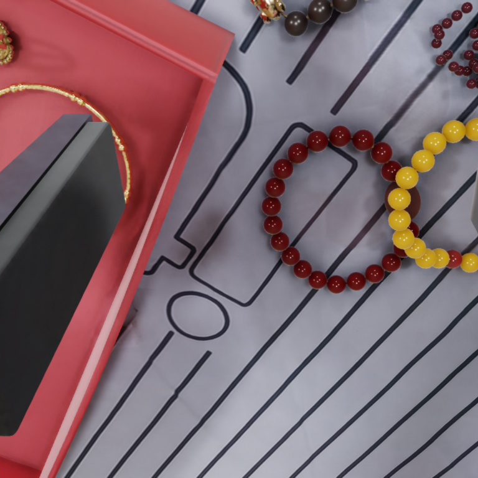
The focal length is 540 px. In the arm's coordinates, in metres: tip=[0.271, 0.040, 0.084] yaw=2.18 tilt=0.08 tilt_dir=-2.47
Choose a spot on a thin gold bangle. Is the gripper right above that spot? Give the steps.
Thin gold bangle: pixel (129, 190)
Going straight down, the gripper lands at: (292, 37)
Offset right in the image: about -0.060 m
Offset up in the image: about -0.051 m
Image right, in the arm's axes = (cos(yaw), sin(yaw)) = (cos(2.18), sin(2.18)) = (-0.572, 0.820)
Image up, in the arm's axes = (-sin(yaw), cos(yaw)) = (-0.820, -0.572)
Move = offset right * image right + offset up * image up = -0.060 * (-0.572, 0.820) + (-0.051) * (-0.820, -0.572) = (0.076, -0.020) m
New position = tip + move = (0.271, 0.040) + (0.076, -0.020) = (0.347, 0.020) m
Distance to move = sqrt(0.076^2 + (-0.020)^2) = 0.079 m
Lined up (within 0.02 m)? 0.079 >= 0.02, so no
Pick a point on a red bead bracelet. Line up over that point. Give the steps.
Red bead bracelet: pixel (389, 168)
Going straight down, the gripper lands at: (292, 37)
Offset right in the image: about 0.034 m
Offset up in the image: about -0.044 m
Image right, in the arm's axes = (cos(yaw), sin(yaw)) = (cos(2.18), sin(2.18)) = (-0.572, 0.820)
Image up, in the arm's axes = (-sin(yaw), cos(yaw)) = (-0.820, -0.572)
Move = offset right * image right + offset up * image up = 0.034 * (-0.572, 0.820) + (-0.044) * (-0.820, -0.572) = (0.017, 0.053) m
New position = tip + move = (0.271, 0.040) + (0.017, 0.053) = (0.288, 0.093) m
Distance to move = sqrt(0.017^2 + 0.053^2) = 0.056 m
Lined up before moving (within 0.02 m)? 0.056 >= 0.02, so no
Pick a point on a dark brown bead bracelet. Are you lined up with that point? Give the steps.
Dark brown bead bracelet: pixel (267, 8)
Going straight down, the gripper lands at: (292, 37)
Offset right in the image: about -0.008 m
Offset up in the image: about 0.009 m
Image right, in the arm's axes = (cos(yaw), sin(yaw)) = (cos(2.18), sin(2.18)) = (-0.572, 0.820)
Image up, in the arm's axes = (-sin(yaw), cos(yaw)) = (-0.820, -0.572)
Move = offset right * image right + offset up * image up = -0.008 * (-0.572, 0.820) + 0.009 * (-0.820, -0.572) = (-0.003, -0.012) m
New position = tip + move = (0.271, 0.040) + (-0.003, -0.012) = (0.268, 0.028) m
Distance to move = sqrt((-0.003)^2 + (-0.012)^2) = 0.012 m
Lined up (within 0.02 m)? 0.012 < 0.02, so yes
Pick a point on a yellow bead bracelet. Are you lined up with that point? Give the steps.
Yellow bead bracelet: pixel (454, 257)
Going straight down, the gripper lands at: (292, 37)
Offset right in the image: about 0.062 m
Offset up in the image: about -0.081 m
Image right, in the arm's axes = (cos(yaw), sin(yaw)) = (cos(2.18), sin(2.18)) = (-0.572, 0.820)
Image up, in the arm's axes = (-sin(yaw), cos(yaw)) = (-0.820, -0.572)
Move = offset right * image right + offset up * image up = 0.062 * (-0.572, 0.820) + (-0.081) * (-0.820, -0.572) = (0.031, 0.097) m
New position = tip + move = (0.271, 0.040) + (0.031, 0.097) = (0.302, 0.137) m
Distance to move = sqrt(0.031^2 + 0.097^2) = 0.102 m
Lined up (within 0.02 m)? 0.102 >= 0.02, so no
